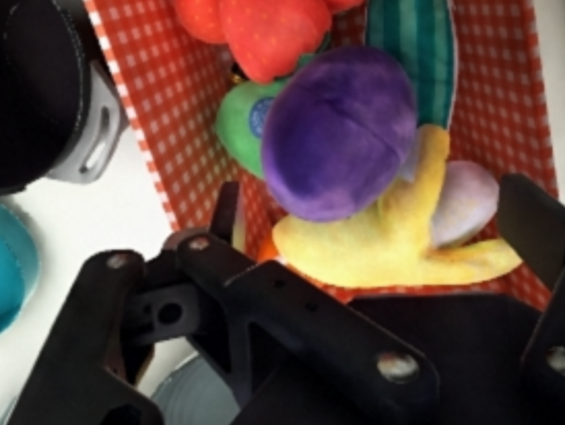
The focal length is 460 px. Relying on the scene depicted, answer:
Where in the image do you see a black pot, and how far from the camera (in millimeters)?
(11,48), 276 millimeters

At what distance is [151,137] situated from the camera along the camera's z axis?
21.0 cm

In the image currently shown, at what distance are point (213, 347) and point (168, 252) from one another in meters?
0.026

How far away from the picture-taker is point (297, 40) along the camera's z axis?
0.194m

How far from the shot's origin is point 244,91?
242 millimetres

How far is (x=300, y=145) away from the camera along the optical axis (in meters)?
0.184

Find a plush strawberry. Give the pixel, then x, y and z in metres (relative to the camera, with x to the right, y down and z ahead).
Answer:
(291,27), at (0.004, -0.083, 0.192)

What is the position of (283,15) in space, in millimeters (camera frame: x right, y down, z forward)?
(0, -88, 191)

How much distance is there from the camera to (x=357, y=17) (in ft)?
0.866

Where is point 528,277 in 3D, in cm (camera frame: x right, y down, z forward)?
(13.4, 3.0, 26.7)

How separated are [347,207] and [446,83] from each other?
8.7 centimetres

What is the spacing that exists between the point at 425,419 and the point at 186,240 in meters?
0.066

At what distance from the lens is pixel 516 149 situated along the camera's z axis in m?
0.228

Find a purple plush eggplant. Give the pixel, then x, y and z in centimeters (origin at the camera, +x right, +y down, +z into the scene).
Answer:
(306, 139), at (0.9, -3.2, 18.3)

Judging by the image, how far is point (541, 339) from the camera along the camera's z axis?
0.263 feet

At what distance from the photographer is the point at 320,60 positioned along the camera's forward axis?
195 mm

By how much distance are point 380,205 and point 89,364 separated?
0.179 meters
